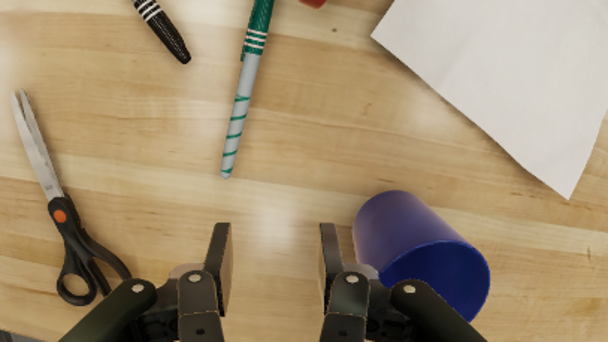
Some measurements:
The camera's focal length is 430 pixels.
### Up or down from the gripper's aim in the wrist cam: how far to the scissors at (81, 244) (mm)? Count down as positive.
69

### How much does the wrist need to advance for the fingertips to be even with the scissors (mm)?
102

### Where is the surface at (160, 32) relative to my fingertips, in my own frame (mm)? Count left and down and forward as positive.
74, -81, 115

